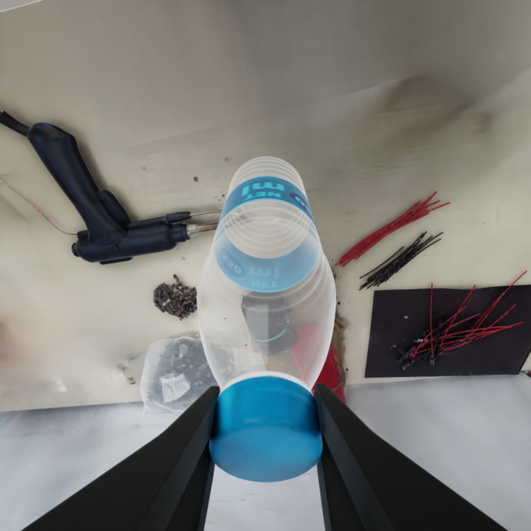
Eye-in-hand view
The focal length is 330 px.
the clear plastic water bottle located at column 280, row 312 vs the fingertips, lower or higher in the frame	higher
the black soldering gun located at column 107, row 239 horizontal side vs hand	left
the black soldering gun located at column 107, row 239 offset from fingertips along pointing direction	23.3 centimetres
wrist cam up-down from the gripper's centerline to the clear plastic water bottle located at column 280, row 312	up by 2.7 centimetres
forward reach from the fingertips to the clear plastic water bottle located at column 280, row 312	1.2 centimetres
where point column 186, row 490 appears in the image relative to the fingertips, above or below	below
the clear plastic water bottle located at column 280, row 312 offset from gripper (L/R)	right by 0.4 centimetres
